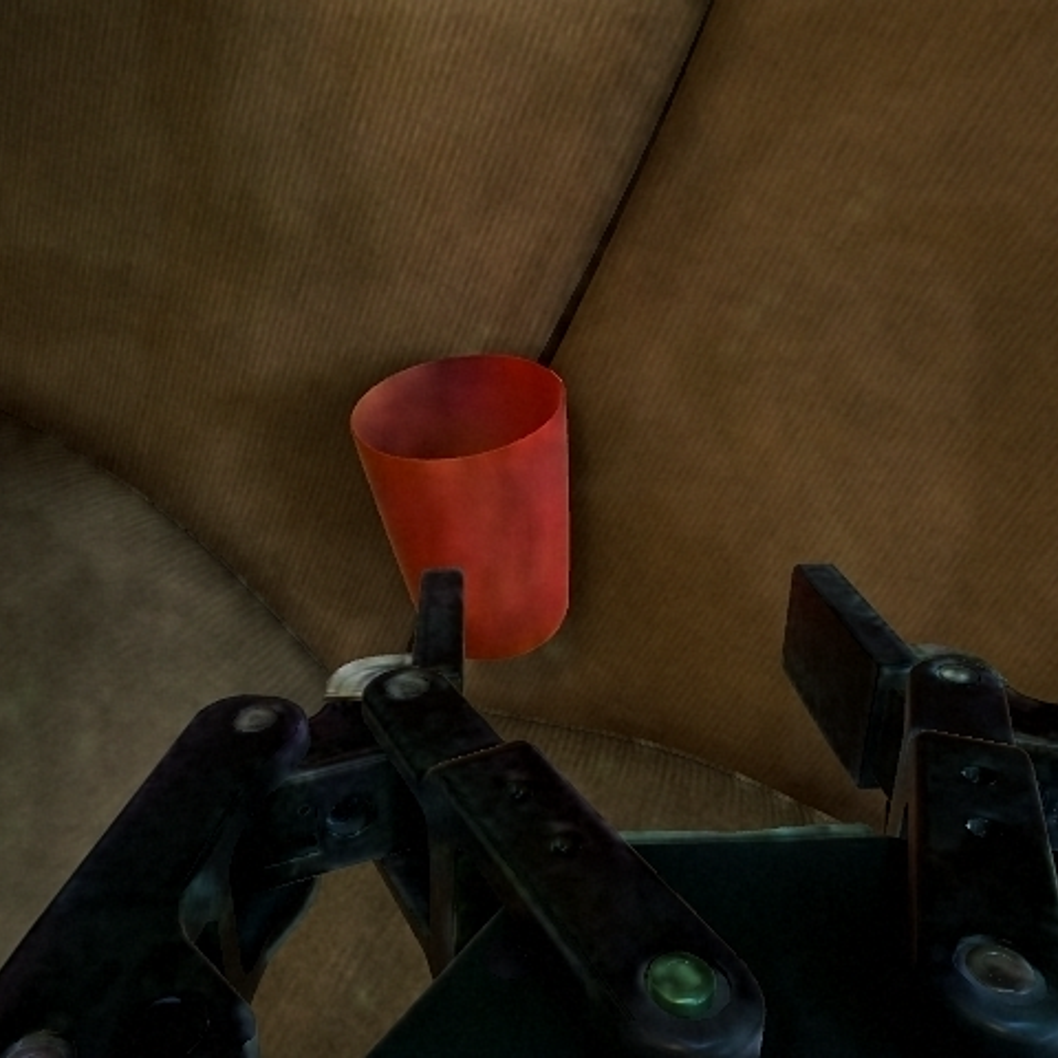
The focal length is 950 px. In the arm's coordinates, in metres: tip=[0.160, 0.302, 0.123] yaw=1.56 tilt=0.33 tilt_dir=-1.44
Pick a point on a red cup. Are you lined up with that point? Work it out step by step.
Red cup: pixel (446, 472)
Going straight down, the gripper lands at: (705, 378)
Offset right in the picture ≈ -0.072 m
Offset up in the picture ≈ -0.020 m
Picture right, in the arm's axes = (cos(yaw), sin(yaw)) = (cos(1.56), sin(1.56)) = (0.011, 1.000)
Picture up, in the arm's axes = (-sin(yaw), cos(yaw)) = (-1.000, 0.011)
Move = offset right × picture right + offset up × picture up = -0.072 × (0.011, 1.000) + (-0.020) × (-1.000, 0.011) = (0.019, -0.072) m
Goal = tip + move = (0.160, 0.302) + (0.019, -0.072) = (0.179, 0.230) m
Distance to move = √(0.019² + (-0.072)²) = 0.074 m
Lined up (within 0.02 m)? 0.074 ≥ 0.02, so no
